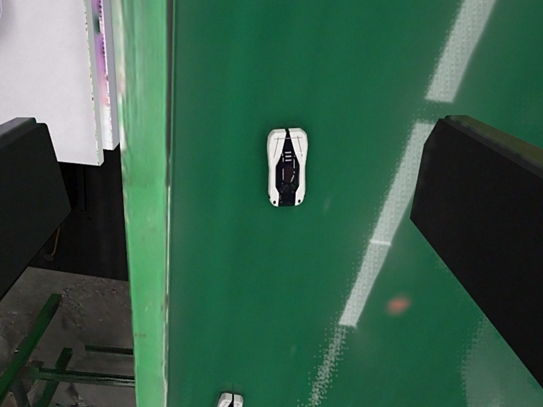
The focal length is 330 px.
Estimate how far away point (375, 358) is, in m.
0.409
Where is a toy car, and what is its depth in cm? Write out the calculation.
Pixel: (292, 148)
Edges: (269, 167), (304, 167)
Apparent size = 304 − 269 = 35 px
True size ≈ 3.0 cm
Depth = focal length × true size ÷ apparent size = 330 × 3.0 ÷ 35 = 28.3 cm
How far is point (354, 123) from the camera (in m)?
0.267
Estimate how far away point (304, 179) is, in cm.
28.0
